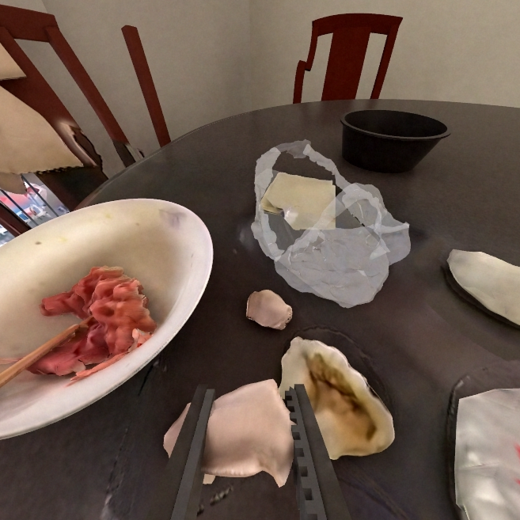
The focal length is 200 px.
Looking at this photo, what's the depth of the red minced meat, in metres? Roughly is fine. 0.14
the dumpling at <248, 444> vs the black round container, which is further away black round container
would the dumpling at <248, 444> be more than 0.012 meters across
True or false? true
